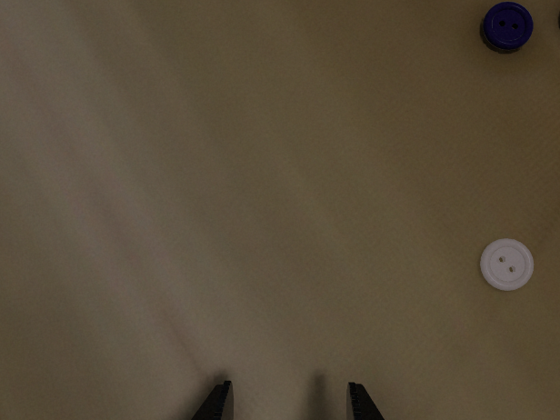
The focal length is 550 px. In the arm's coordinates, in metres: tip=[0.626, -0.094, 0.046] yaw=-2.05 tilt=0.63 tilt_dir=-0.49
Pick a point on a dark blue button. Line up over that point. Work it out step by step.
Dark blue button: at (518, 31)
Where the gripper would land: (292, 378)
Offset right in the picture ≈ 0.052 m
Offset up in the picture ≈ 0.079 m
Picture right, in the arm's axes = (cos(yaw), sin(yaw)) = (cos(-2.05), sin(-2.05)) = (-0.461, -0.887)
Picture up, in the arm's axes = (-sin(yaw), cos(yaw)) = (0.887, -0.461)
Move = offset right * picture right + offset up * picture up = 0.052 * (-0.461, -0.887) + 0.079 * (0.887, -0.461) = (0.046, -0.083) m
Goal = tip + move = (0.626, -0.094) + (0.046, -0.083) = (0.672, -0.177) m
Length of the move = sqrt(0.046^2 + (-0.083)^2) = 0.095 m
Lined up before moving (within 0.02 m)? 0.095 >= 0.02, so no
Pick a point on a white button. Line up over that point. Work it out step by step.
White button: at (522, 265)
Where the gripper would land: (292, 378)
Offset right in the picture ≈ 0.051 m
Offset up in the picture ≈ 0.024 m
Picture right, in the arm's axes = (cos(yaw), sin(yaw)) = (cos(-2.05), sin(-2.05)) = (-0.461, -0.887)
Picture up, in the arm's axes = (-sin(yaw), cos(yaw)) = (0.887, -0.461)
Move = offset right * picture right + offset up * picture up = 0.051 * (-0.461, -0.887) + 0.024 * (0.887, -0.461) = (-0.002, -0.056) m
Goal = tip + move = (0.626, -0.094) + (-0.002, -0.056) = (0.624, -0.150) m
Length of the move = sqrt((-0.002)^2 + (-0.056)^2) = 0.056 m
Lined up before moving (within 0.02 m)? 0.056 >= 0.02, so no
